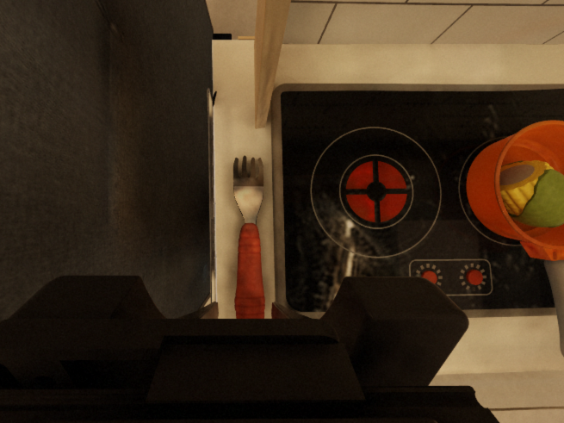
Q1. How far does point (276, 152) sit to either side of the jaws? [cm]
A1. 2.6 cm to the right

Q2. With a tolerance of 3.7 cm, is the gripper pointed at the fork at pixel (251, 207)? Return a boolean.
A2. false

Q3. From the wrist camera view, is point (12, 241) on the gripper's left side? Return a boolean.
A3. true

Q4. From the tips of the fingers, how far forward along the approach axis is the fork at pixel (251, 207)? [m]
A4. 0.049 m

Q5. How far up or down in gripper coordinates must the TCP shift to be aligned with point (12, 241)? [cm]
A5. 3.5 cm up

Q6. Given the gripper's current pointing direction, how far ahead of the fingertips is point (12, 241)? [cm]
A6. 2.8 cm

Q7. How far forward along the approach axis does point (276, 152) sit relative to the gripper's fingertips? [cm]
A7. 7.4 cm

